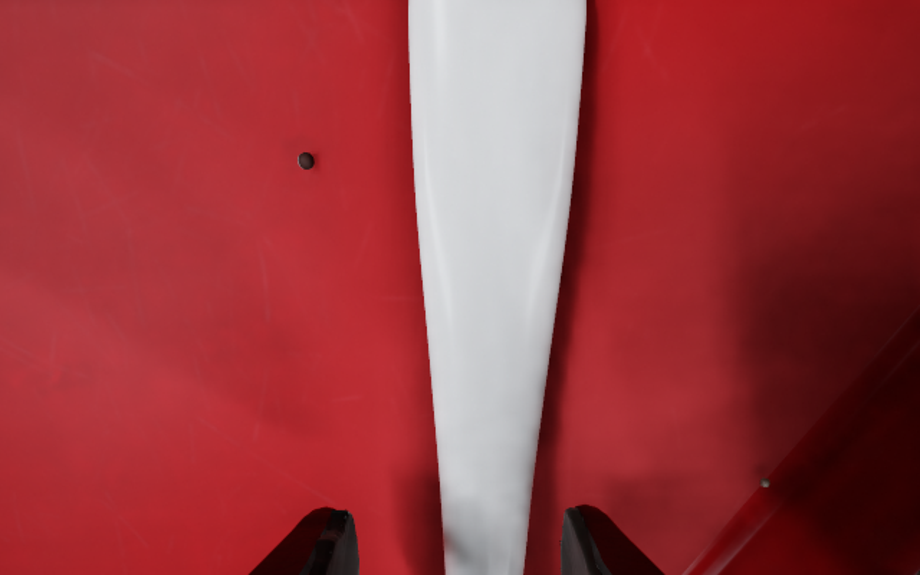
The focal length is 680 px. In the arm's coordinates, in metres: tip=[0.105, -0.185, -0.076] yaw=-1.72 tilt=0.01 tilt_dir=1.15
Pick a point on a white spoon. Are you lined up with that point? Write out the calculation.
White spoon: pixel (499, 75)
Going straight down, the gripper lands at: (456, 523)
Offset right in the picture ≈ 0.006 m
Offset up in the picture ≈ 0.062 m
Picture right, in the arm's axes = (cos(yaw), sin(yaw)) = (cos(-1.72), sin(-1.72)) = (-0.149, -0.989)
Picture up, in the arm's axes = (-sin(yaw), cos(yaw)) = (0.989, -0.149)
Move = offset right · picture right + offset up · picture up = 0.006 · (-0.149, -0.989) + 0.062 · (0.989, -0.149) = (0.060, -0.015) m
Goal = tip + move = (0.105, -0.185) + (0.060, -0.015) = (0.165, -0.200) m
Length of the move = √(0.060² + (-0.015)²) = 0.062 m
Lined up (within 0.02 m)? 0.062 ≥ 0.02, so no
